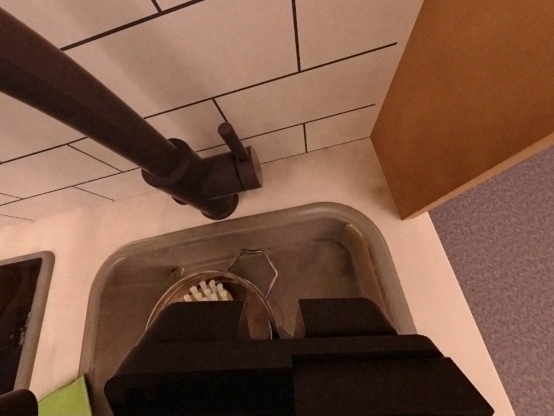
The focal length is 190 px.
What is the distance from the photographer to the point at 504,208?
2.199 feet

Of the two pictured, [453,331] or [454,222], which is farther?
[454,222]

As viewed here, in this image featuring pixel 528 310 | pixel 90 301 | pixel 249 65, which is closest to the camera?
pixel 249 65

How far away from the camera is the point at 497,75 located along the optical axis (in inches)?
2.33

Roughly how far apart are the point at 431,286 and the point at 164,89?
196mm

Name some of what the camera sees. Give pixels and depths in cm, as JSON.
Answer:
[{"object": "tap lever", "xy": [247, 170], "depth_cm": 11.9}]

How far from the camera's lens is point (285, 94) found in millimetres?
114

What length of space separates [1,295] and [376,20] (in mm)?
356

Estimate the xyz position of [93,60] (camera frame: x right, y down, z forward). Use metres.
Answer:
(-0.078, -0.063, 0.086)

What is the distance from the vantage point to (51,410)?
14.0 centimetres

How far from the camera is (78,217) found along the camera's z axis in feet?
0.658

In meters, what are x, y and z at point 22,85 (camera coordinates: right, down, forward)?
(-0.071, -0.034, 0.056)

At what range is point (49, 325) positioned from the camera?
169 millimetres

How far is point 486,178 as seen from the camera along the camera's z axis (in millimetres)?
76

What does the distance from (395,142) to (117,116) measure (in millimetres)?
148

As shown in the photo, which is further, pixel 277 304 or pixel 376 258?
pixel 277 304

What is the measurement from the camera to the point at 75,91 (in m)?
0.064

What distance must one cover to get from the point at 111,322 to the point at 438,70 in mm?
274
